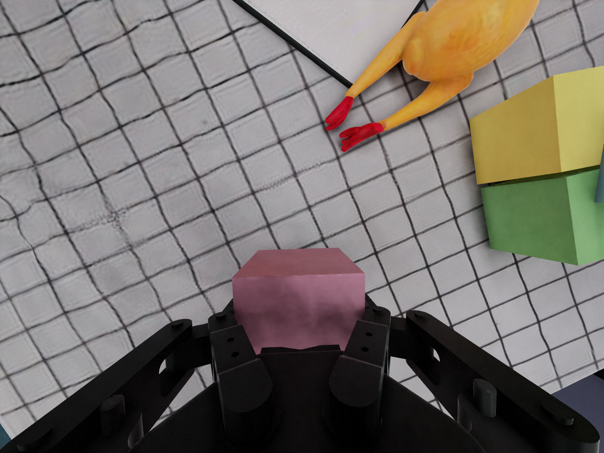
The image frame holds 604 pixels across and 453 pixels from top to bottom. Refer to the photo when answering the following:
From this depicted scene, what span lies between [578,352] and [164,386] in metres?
0.43

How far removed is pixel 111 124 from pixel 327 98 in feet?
0.74

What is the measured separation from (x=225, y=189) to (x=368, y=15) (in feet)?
0.75

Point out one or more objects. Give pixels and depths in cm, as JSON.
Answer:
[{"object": "orange rubber chicken", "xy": [432, 40], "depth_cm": 16.3}, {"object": "yellow cube", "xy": [515, 144], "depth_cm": 17.6}]

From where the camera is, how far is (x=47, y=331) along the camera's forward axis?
0.22 meters

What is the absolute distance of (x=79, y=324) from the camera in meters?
0.22

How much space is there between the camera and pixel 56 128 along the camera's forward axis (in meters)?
0.20

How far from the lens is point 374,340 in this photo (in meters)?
0.07

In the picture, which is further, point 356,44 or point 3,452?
point 356,44

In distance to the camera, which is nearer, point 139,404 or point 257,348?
point 139,404

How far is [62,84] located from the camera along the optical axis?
0.20 meters

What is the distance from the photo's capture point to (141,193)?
21.3 centimetres

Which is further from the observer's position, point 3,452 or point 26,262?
point 26,262

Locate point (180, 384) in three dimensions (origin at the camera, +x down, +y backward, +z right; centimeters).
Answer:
(6.9, -8.6, -5.3)

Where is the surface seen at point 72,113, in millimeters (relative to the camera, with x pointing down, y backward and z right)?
(-116, -204, -235)

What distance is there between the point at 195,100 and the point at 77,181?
0.494ft

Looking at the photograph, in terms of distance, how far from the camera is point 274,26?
198 millimetres

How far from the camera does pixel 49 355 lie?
0.22 metres
